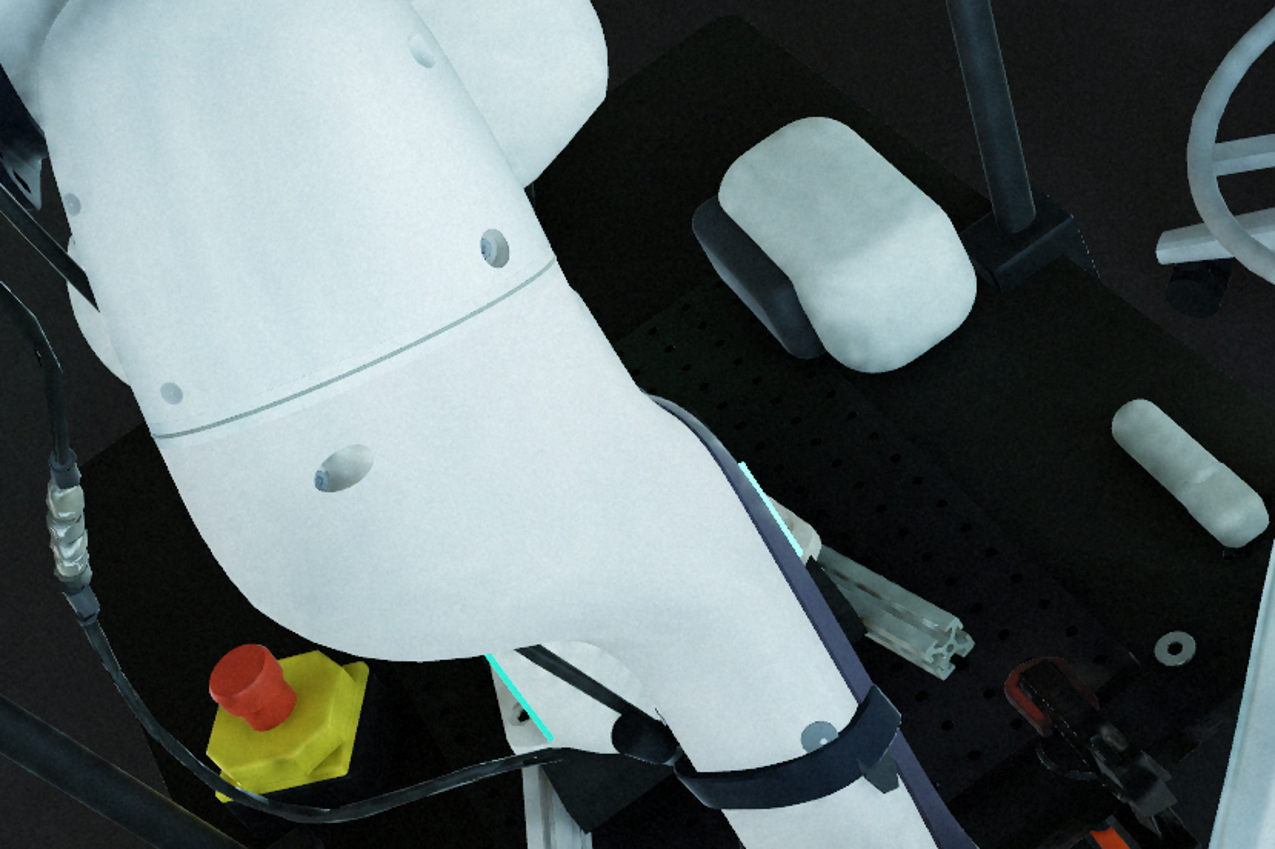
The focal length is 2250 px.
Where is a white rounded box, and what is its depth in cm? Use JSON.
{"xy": [815, 286], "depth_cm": 126.3}
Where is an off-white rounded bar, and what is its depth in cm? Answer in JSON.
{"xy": [1221, 506], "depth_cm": 110.1}
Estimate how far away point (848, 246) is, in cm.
126.5
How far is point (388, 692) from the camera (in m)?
1.261
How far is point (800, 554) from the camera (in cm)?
114.3
